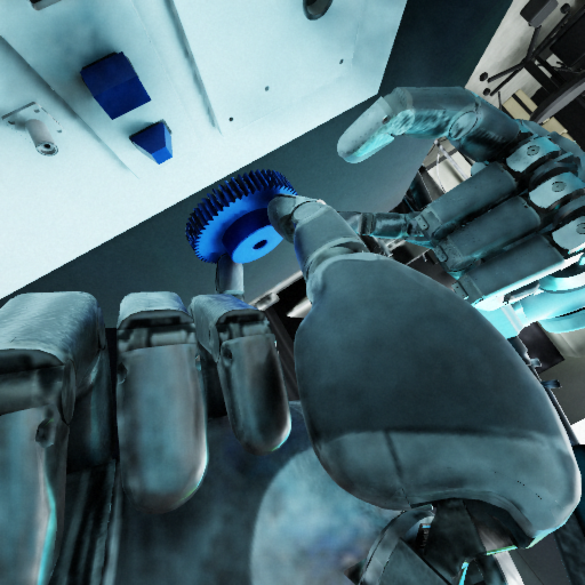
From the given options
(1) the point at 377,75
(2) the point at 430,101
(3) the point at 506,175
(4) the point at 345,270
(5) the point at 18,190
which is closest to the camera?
(4) the point at 345,270

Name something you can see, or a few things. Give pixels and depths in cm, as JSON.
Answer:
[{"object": "blue small block", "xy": [102, 82], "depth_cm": 11.6}]

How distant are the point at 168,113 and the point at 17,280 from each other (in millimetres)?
186

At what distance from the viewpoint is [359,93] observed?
0.783ft

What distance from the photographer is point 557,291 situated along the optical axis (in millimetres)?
166

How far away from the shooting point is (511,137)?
0.425 feet

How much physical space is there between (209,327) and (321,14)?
19.2 centimetres

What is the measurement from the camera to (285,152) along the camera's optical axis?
265 mm

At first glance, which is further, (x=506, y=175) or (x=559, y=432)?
(x=506, y=175)

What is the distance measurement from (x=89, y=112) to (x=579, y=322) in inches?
14.83

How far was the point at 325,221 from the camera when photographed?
9.2cm

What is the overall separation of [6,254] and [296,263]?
50.9 cm

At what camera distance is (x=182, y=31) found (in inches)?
5.04

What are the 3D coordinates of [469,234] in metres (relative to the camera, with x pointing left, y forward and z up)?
(-0.093, 0.139, 0.030)

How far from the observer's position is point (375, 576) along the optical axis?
42 millimetres

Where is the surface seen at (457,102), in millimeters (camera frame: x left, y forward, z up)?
(-69, 111, 80)

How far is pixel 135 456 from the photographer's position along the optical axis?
1.63 inches

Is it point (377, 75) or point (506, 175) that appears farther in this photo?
point (377, 75)
